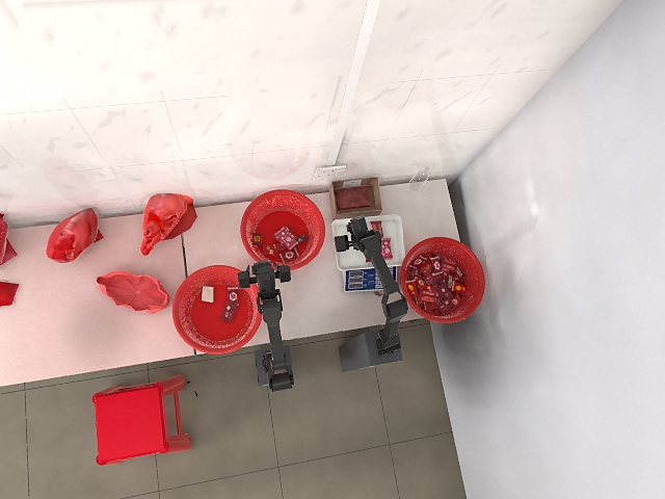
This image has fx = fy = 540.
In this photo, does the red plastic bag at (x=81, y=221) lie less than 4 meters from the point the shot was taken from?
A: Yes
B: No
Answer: A
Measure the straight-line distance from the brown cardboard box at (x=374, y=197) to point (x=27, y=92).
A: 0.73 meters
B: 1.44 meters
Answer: B
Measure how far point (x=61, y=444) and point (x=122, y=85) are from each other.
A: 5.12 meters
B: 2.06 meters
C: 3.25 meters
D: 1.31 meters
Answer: B
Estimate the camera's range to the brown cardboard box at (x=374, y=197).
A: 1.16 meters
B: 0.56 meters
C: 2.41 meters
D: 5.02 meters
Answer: C
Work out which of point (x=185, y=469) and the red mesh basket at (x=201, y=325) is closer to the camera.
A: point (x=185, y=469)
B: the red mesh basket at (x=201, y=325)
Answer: B
